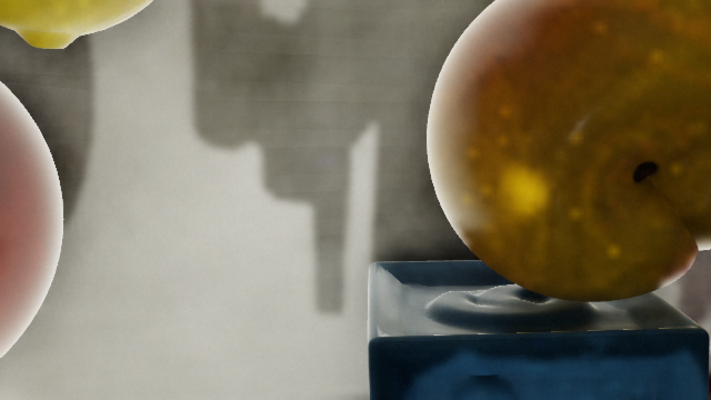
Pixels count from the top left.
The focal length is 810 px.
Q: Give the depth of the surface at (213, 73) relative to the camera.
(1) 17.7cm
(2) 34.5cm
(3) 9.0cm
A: 1
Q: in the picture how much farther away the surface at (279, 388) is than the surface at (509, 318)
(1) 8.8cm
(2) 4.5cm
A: 2
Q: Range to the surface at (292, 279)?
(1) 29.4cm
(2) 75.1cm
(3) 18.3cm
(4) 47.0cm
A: 3
